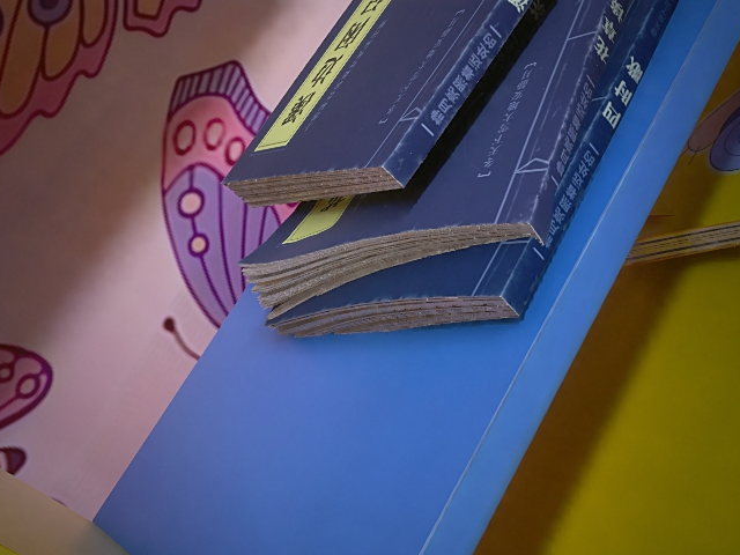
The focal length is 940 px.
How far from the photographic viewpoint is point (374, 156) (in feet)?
0.83

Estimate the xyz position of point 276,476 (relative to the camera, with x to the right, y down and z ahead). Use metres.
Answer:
(-0.027, 0.059, 0.275)

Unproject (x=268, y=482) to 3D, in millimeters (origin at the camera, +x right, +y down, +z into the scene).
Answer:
(-30, 61, 276)

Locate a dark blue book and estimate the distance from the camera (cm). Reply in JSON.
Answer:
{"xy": [303, 153], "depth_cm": 30.2}

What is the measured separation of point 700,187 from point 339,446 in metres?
0.21

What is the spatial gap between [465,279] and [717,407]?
15.4 cm

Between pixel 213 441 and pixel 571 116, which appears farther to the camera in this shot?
pixel 213 441

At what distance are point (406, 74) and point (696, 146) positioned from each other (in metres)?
0.18

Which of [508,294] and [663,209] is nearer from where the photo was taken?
[508,294]

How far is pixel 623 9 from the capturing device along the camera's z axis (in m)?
0.27

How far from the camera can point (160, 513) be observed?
32.1cm

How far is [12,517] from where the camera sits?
21.3 cm

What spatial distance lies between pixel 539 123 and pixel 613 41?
39 mm

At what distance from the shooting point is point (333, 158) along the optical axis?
277 mm

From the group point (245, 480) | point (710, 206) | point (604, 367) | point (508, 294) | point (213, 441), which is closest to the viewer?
point (508, 294)

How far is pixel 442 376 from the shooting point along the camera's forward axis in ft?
0.79

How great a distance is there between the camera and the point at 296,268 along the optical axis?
0.980 feet

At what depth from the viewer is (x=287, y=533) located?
251 mm
